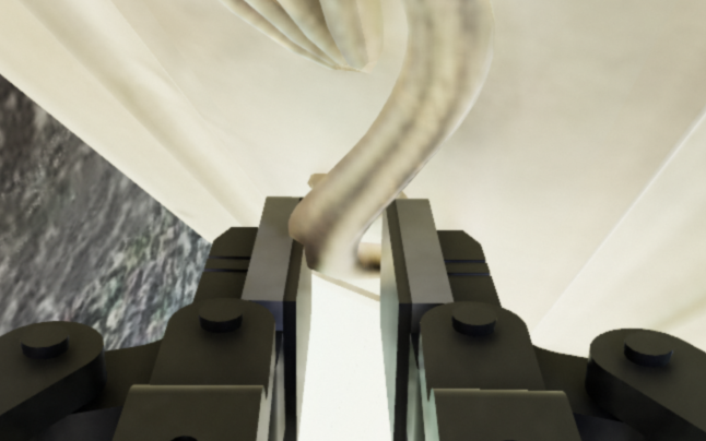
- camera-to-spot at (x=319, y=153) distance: 178mm
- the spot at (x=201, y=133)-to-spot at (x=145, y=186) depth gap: 97mm
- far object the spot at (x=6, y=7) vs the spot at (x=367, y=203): the spot at (x=6, y=7)
